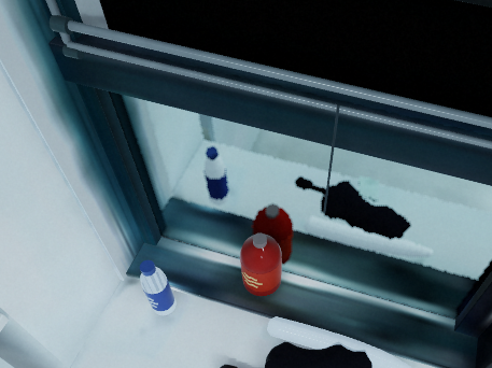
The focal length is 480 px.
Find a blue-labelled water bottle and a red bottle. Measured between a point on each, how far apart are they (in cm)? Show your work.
Blue-labelled water bottle: pixel (167, 301), depth ≈ 116.1 cm
Red bottle: pixel (256, 268), depth ≈ 112.1 cm
Gap across the image ≈ 23.5 cm
Depth gap = 116.1 - 112.1 = 4.0 cm
Straight-line distance = √(gap across the image² + depth gap²) = √(23.5² + 4.0²) = 23.8 cm
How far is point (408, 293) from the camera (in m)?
1.194
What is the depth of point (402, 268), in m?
1.113
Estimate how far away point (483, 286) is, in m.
1.047
